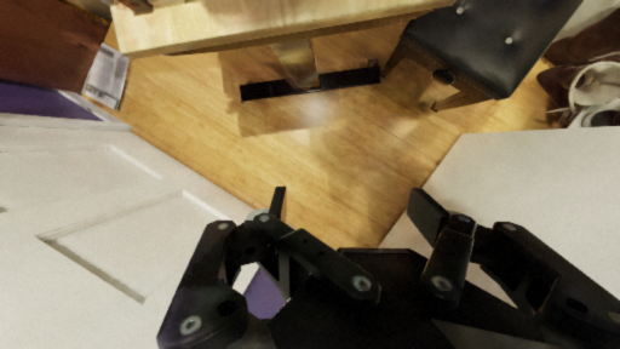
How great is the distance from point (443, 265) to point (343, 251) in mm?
36

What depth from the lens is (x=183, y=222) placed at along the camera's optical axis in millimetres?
846

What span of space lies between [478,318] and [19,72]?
1645 mm

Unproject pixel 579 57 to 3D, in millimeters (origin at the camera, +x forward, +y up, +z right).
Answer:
(894, 452, 1043)

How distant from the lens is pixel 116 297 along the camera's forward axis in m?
0.49

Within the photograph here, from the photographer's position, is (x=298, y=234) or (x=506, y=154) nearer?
(x=298, y=234)

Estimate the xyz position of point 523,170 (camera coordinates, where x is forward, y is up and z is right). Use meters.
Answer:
(0.639, 0.012, 0.592)

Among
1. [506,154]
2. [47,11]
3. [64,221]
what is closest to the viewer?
[64,221]

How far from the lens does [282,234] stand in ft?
0.33

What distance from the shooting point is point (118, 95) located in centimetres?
121.1

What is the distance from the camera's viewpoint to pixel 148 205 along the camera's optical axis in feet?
2.68

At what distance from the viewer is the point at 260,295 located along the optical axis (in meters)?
0.71

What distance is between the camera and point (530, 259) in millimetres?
95

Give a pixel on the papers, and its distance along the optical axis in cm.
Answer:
[102,72], 120.8 cm

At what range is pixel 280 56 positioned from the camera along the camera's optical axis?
1.903ft

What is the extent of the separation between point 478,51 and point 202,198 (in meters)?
1.10

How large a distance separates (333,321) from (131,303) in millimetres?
623

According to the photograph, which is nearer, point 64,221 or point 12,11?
point 64,221
